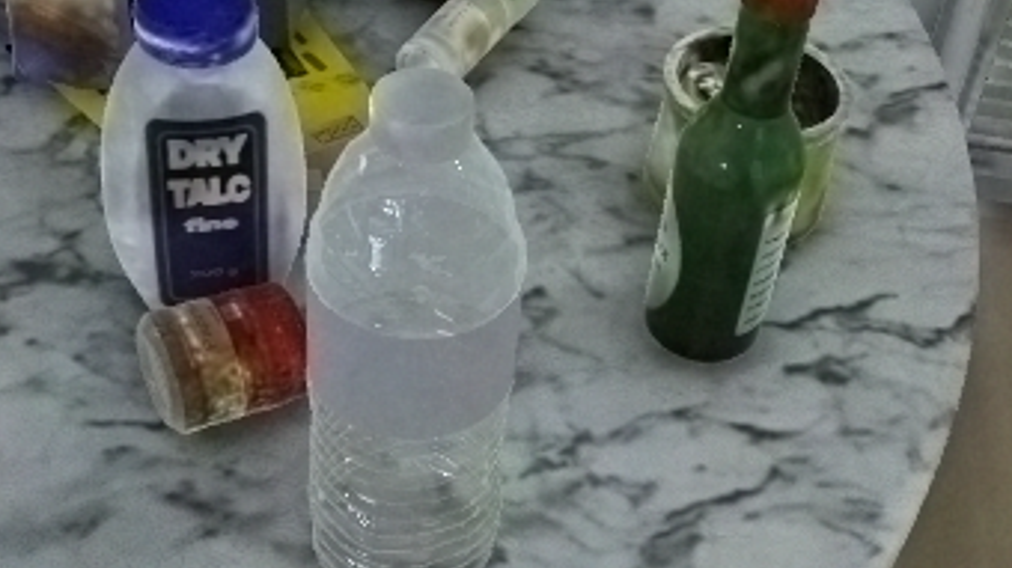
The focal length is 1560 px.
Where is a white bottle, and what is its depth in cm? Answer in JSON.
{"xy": [242, 206], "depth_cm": 57.4}
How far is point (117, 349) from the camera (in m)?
0.60
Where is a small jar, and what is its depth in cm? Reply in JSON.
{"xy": [227, 376], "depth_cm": 55.0}
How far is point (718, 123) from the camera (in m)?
0.56
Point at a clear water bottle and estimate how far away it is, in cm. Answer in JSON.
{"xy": [418, 266], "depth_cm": 42.1}
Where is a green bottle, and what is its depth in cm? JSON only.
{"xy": [742, 159], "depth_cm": 55.7}
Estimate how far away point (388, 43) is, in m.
0.75
